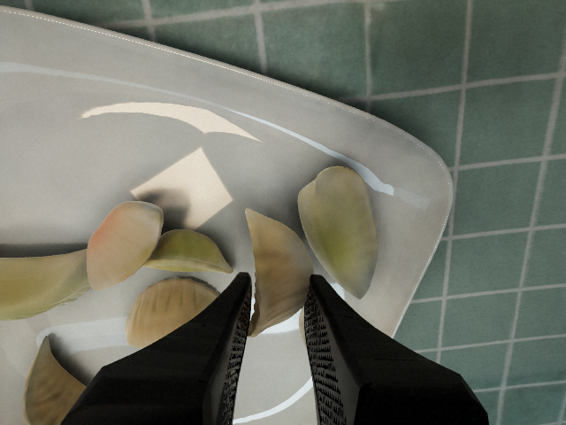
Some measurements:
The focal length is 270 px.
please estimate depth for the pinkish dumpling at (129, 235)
12 cm
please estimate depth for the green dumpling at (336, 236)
12 cm
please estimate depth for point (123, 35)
10 cm
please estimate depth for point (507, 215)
15 cm
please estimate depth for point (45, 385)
14 cm
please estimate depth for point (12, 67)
11 cm
